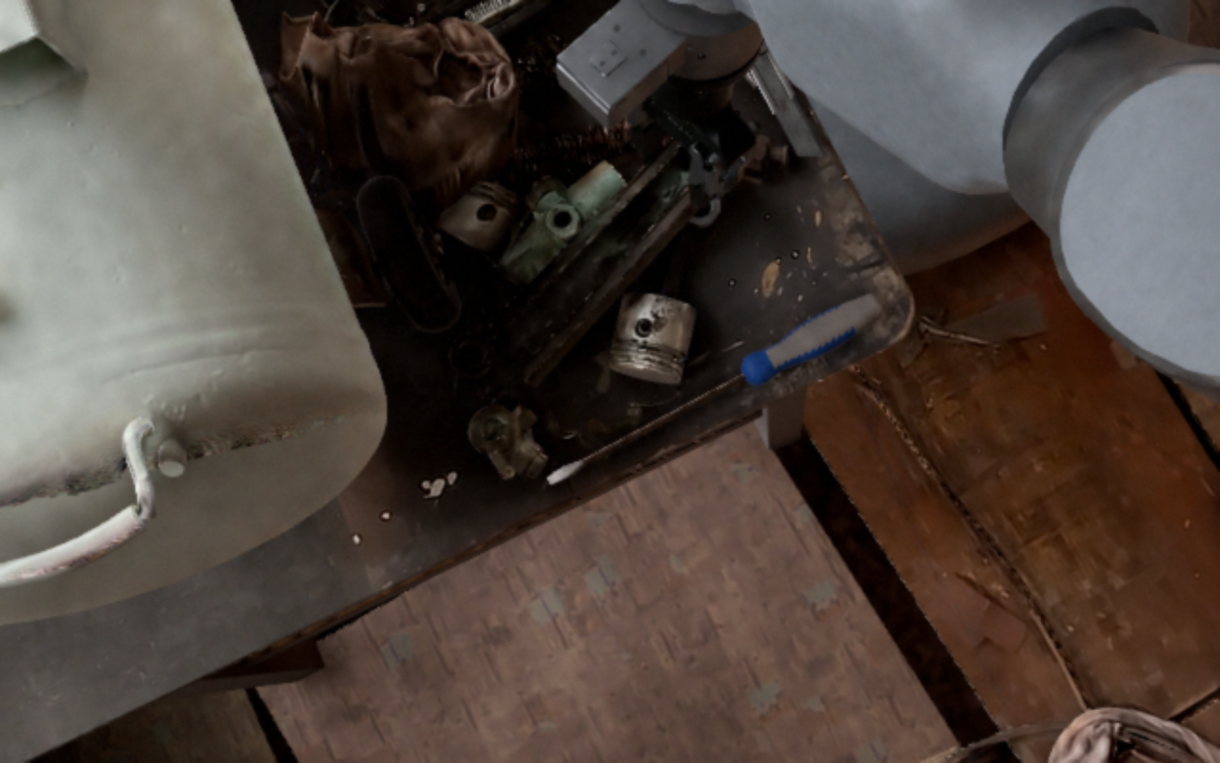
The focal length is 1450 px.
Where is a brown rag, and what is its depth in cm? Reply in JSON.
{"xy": [435, 82], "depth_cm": 95.9}
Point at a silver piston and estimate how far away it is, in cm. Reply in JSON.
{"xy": [670, 323], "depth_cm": 95.8}
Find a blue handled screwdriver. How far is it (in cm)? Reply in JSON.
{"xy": [866, 308], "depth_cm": 96.9}
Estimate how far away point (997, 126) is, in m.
0.485
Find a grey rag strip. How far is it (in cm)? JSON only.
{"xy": [1095, 733], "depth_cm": 159.5}
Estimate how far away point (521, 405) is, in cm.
99.2
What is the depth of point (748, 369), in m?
0.975
